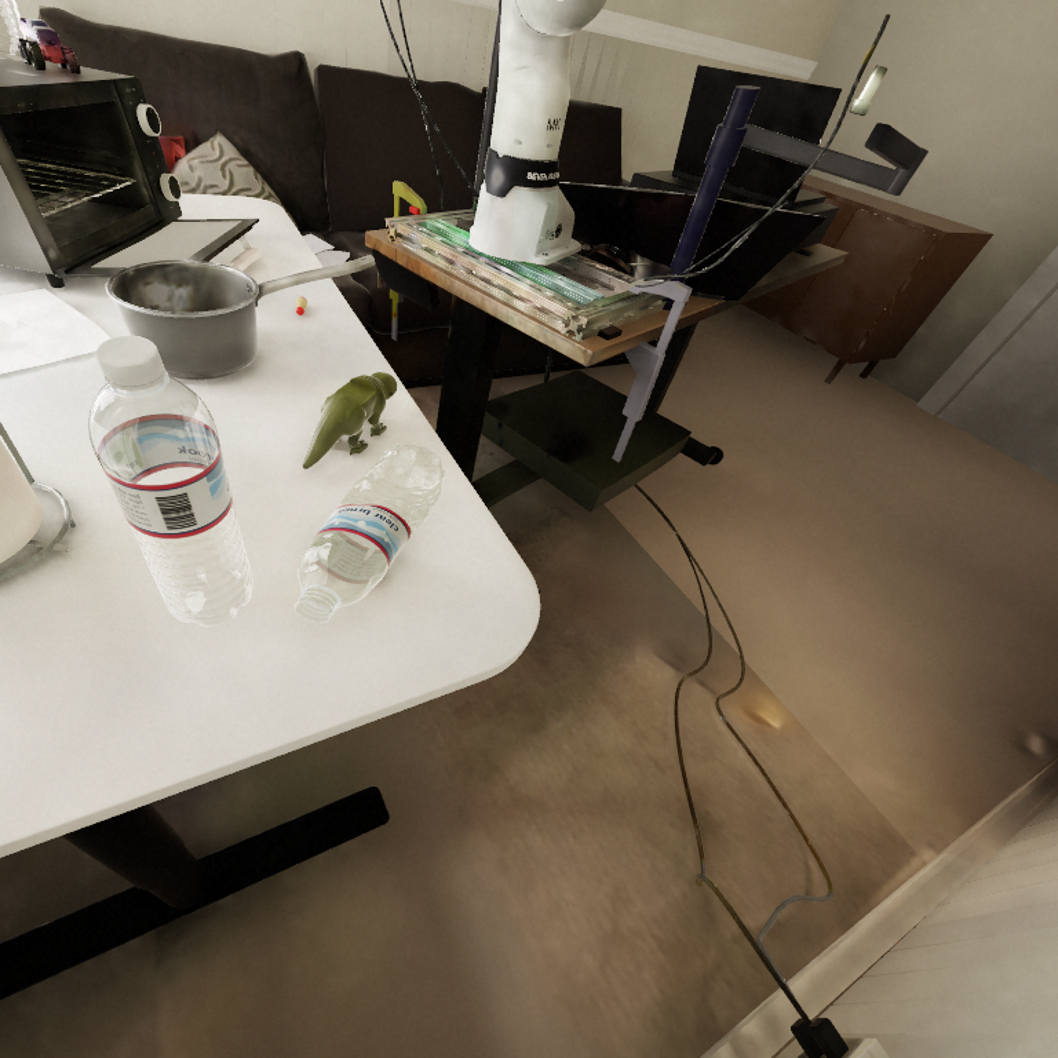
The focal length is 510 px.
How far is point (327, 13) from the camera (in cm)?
187.7
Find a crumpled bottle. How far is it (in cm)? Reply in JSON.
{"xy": [390, 522], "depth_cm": 39.4}
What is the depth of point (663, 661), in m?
1.30
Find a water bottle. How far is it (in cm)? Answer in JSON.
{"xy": [208, 564], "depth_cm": 32.3}
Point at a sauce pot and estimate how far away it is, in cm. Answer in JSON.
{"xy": [221, 314], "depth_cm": 53.7}
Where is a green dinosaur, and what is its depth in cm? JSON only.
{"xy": [347, 405], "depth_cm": 49.2}
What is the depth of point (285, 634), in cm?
37.1
